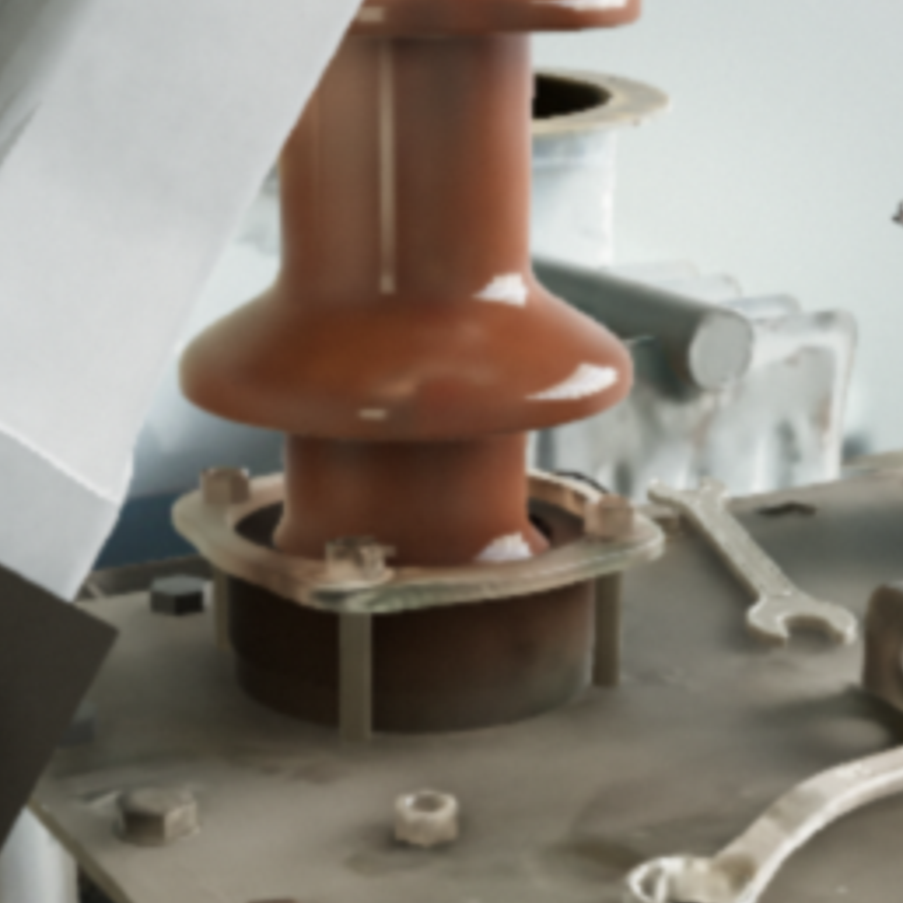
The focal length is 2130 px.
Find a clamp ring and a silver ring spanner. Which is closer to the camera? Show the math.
Clamp ring: pixel (519, 638), depth ≈ 60.7 cm
Silver ring spanner: pixel (729, 890), depth ≈ 49.9 cm
Compare the depths: 49.9 < 60.7
Closer to the camera: silver ring spanner
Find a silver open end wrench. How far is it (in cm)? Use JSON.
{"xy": [813, 614], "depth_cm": 68.8}
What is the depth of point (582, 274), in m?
1.199
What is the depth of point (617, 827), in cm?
54.8
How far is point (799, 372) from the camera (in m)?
1.185
